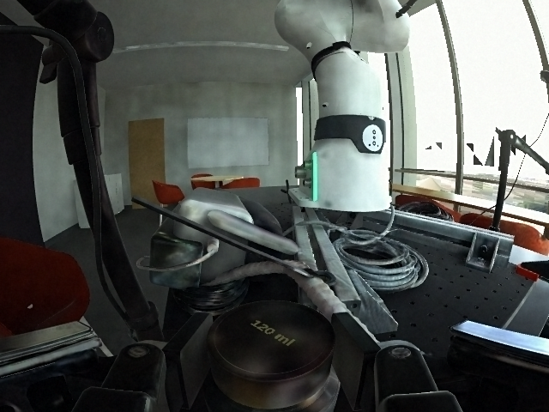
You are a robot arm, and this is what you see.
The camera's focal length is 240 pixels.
Input: What is the distance between the camera and the grey cable coil at x=395, y=284 (centimetres)?
Output: 20.3 centimeters
Input: Which of point x=405, y=381 or point x=27, y=264 is the shorter distance from the camera?
Output: point x=405, y=381
Input: How much depth separates point x=352, y=150 from point x=162, y=308 (centimetres)?
Output: 119.0 centimeters
